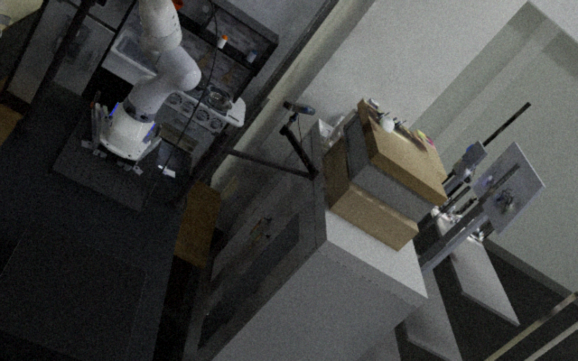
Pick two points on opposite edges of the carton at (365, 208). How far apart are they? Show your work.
Physical size: about 48.2 cm
Edges: (324, 158), (399, 249)
Size in pixels = sqrt((399 - 324)^2 + (249 - 158)^2) = 118 px
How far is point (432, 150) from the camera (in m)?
2.456
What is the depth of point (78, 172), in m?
1.793
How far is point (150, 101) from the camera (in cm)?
189.9
